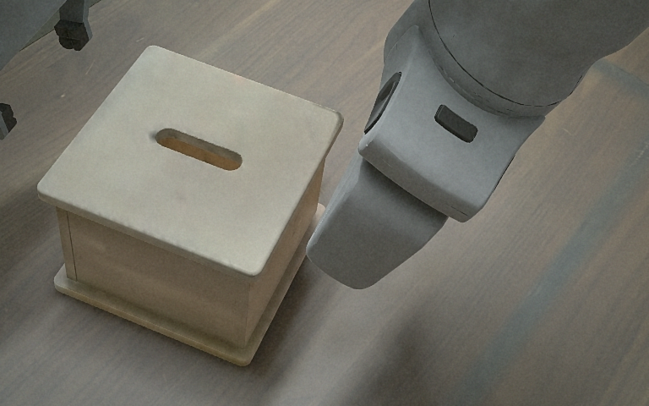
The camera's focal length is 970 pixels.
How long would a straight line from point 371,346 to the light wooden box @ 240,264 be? About 148 millimeters apart.
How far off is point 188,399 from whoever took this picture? It's roughly 636 millimeters from the lens.
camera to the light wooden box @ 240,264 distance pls 573 millimeters.
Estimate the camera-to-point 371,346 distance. 678 millimeters, roughly.
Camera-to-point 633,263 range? Somewhere near 751 millimeters.
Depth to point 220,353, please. It's 651 millimeters away.
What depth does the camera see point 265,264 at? 578 millimeters.
